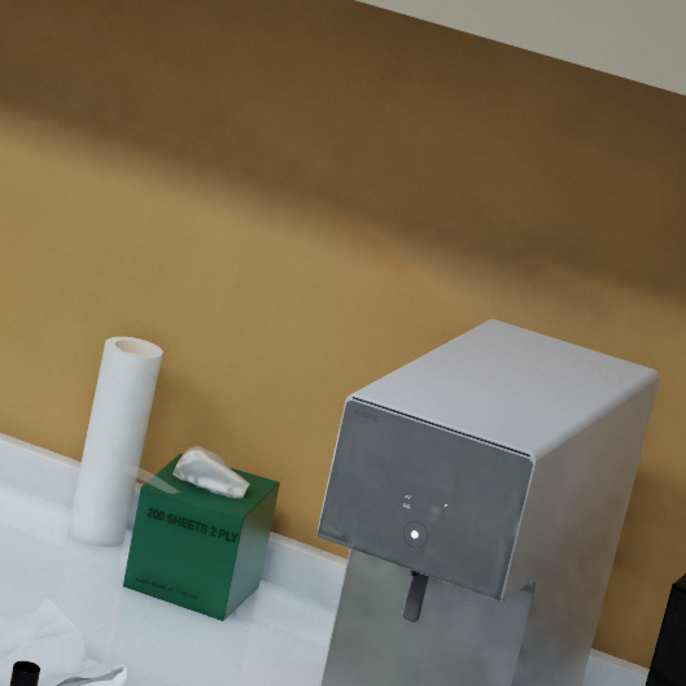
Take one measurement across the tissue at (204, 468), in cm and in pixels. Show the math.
Real span ~ 7.6 cm
Opposite edges: (180, 458), (247, 488)
Apparent span = sqrt((247 - 180)**2 + (488 - 458)**2) = 73 px
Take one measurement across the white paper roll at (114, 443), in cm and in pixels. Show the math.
Real span ~ 22.1 cm
Opposite edges: (94, 545), (135, 338)
Apparent span = sqrt((135 - 94)**2 + (545 - 338)**2) = 211 px
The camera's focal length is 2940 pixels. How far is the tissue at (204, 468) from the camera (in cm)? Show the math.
Depth = focal length * real span / apparent span = 2940 * 7.6 / 73 = 306.1 cm
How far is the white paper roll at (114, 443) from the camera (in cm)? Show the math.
Depth = focal length * real span / apparent span = 2940 * 22.1 / 211 = 307.9 cm
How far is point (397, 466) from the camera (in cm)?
244.9
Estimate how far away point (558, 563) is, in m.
2.559
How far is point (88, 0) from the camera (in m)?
3.003
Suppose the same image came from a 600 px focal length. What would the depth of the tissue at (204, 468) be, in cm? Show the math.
Depth = focal length * real span / apparent span = 600 * 7.6 / 73 = 62.5 cm
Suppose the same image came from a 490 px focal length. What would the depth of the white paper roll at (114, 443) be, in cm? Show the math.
Depth = focal length * real span / apparent span = 490 * 22.1 / 211 = 51.3 cm
